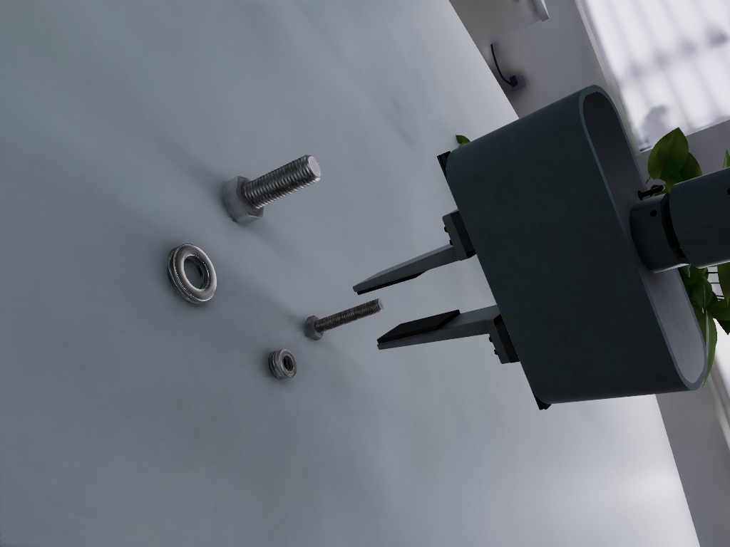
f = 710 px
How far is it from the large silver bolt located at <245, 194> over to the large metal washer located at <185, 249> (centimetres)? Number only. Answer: 7.8
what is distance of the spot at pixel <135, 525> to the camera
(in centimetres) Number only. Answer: 33.1
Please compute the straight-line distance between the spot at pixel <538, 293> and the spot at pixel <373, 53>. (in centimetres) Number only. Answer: 58.2
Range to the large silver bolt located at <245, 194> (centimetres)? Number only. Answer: 48.2
